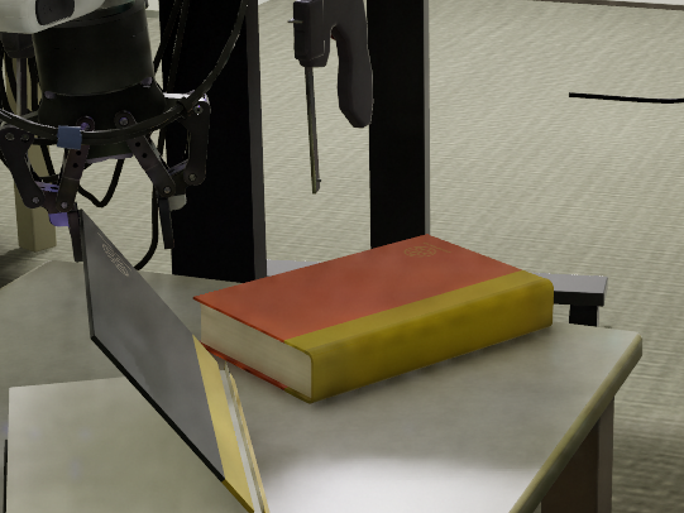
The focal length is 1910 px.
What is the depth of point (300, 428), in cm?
138.0
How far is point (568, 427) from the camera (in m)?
1.381
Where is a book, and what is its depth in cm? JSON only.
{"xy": [151, 497], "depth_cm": 117.3}
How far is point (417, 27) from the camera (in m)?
2.667
